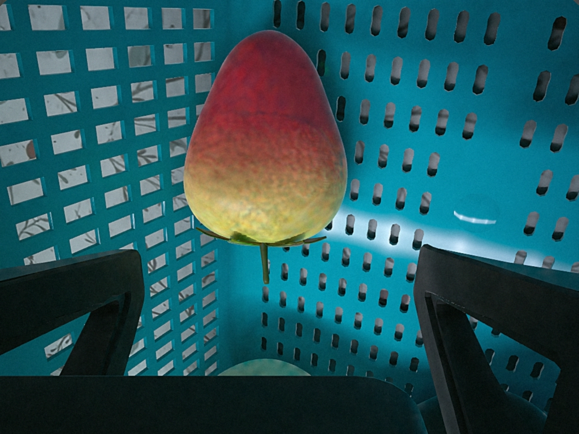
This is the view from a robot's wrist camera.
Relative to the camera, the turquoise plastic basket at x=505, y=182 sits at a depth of 15.4 cm.
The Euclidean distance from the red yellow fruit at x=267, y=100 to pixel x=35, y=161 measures 6.6 cm.
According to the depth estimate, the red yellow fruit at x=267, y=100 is 13.5 cm from the camera.
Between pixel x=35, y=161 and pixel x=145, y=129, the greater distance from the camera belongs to pixel x=145, y=129.
